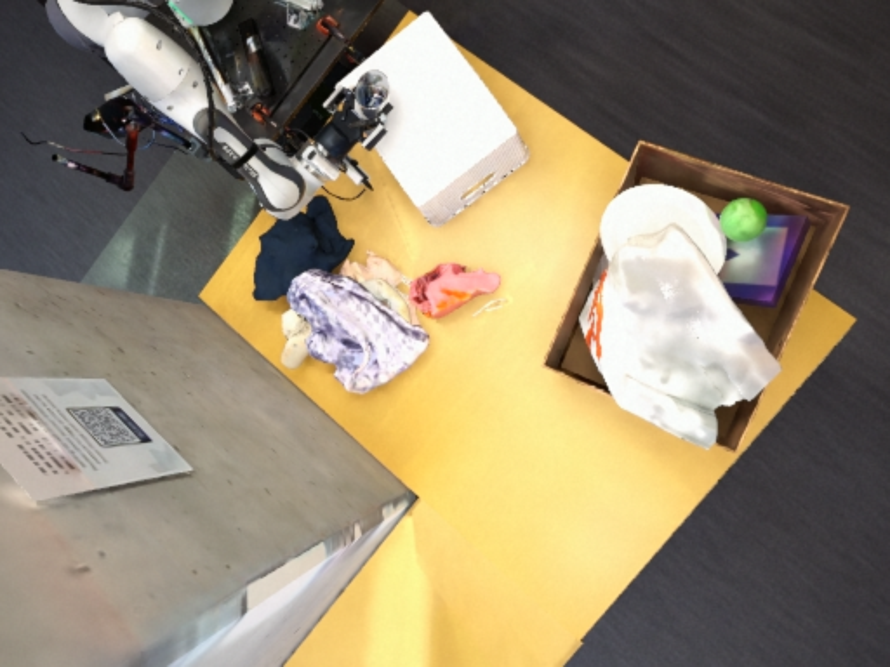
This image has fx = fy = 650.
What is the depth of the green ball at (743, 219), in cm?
114.9
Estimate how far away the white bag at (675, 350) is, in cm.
111.2
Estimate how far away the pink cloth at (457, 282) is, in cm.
154.5
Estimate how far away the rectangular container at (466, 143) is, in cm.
146.5
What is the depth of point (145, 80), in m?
1.100
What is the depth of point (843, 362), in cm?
201.4
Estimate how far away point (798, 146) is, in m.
2.083
